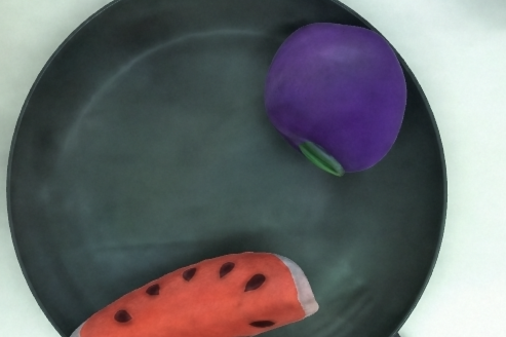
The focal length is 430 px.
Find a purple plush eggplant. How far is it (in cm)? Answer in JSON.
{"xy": [326, 85], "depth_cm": 20.1}
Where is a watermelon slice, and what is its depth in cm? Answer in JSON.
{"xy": [191, 321], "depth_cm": 22.2}
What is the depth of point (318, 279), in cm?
27.1
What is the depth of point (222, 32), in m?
0.264
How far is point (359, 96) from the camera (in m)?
0.205
